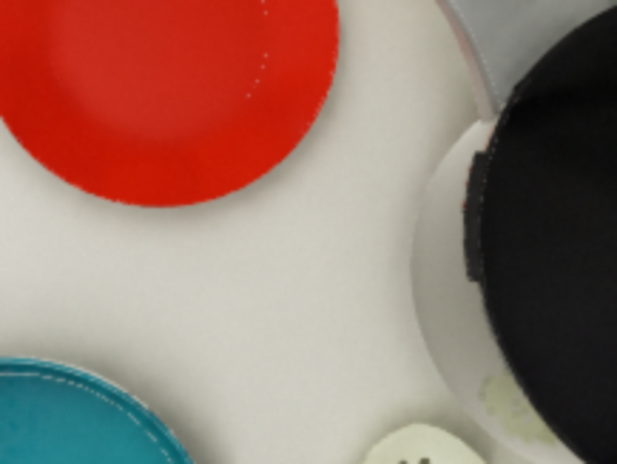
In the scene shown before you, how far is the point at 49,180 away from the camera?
11.47 inches

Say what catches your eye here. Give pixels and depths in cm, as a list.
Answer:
- red saucer (183, 78): 29.6 cm

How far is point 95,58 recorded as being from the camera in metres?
0.292

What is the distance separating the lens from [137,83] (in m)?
0.294

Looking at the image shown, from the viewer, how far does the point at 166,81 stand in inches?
11.61

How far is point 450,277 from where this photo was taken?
244 millimetres

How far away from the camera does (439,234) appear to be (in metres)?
0.256

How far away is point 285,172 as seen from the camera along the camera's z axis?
0.989 ft

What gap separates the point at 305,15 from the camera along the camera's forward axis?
298mm
